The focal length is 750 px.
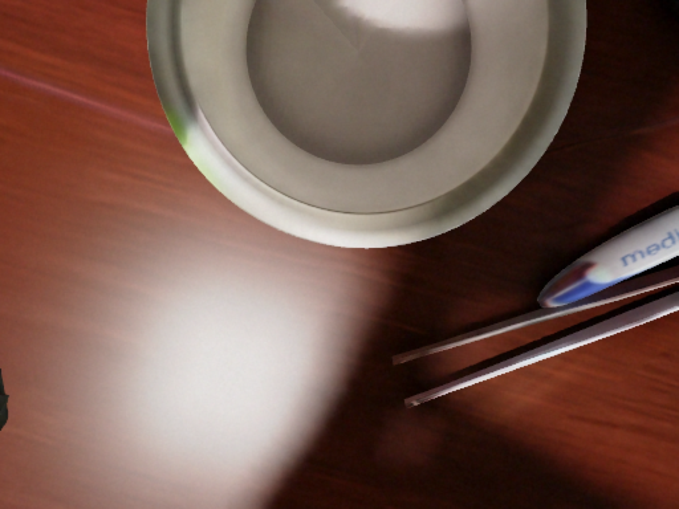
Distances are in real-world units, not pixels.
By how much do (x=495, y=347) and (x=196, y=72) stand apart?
145mm

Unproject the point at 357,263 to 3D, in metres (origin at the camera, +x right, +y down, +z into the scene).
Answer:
(0.006, 0.003, 0.245)

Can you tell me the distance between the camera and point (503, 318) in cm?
24.9

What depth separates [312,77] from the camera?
22.9cm

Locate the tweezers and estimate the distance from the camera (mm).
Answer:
(488, 373), 246 mm

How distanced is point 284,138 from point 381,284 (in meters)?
0.057

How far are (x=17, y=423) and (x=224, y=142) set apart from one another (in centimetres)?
16.3

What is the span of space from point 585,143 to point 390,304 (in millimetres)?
80

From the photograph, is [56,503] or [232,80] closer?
[232,80]

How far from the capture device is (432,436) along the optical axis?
0.258m

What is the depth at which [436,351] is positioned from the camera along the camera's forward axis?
25.1cm

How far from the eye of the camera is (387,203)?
6.14 inches

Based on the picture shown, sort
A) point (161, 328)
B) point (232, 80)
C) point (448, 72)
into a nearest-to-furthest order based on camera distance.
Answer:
point (232, 80)
point (448, 72)
point (161, 328)

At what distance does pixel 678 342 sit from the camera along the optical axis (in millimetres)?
250

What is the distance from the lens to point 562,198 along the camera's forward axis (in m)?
0.240

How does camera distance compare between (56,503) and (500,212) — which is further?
(56,503)

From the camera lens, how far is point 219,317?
0.249 metres

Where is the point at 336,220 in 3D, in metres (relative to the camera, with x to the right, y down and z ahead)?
(-0.001, -0.007, 0.146)
